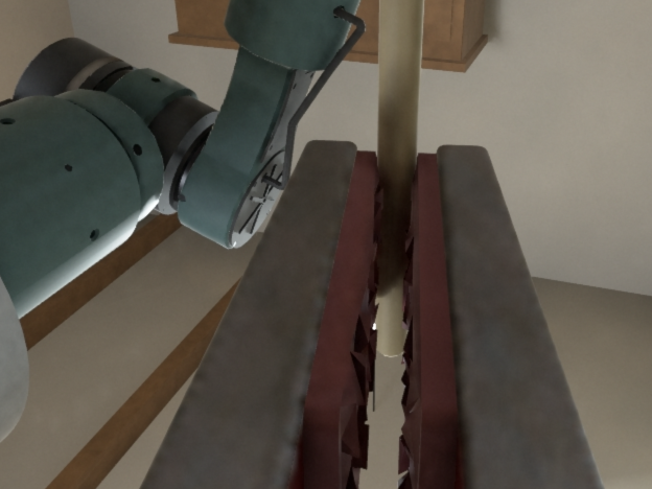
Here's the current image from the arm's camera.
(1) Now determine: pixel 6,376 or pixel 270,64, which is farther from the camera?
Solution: Pixel 270,64.
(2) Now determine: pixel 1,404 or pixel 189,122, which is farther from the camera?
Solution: Pixel 189,122.
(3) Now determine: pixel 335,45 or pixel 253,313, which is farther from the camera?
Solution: Pixel 335,45.
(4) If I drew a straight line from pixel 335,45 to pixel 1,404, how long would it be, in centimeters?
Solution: Around 22.6cm.
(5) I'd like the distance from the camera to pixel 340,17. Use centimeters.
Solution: Around 34.3cm.
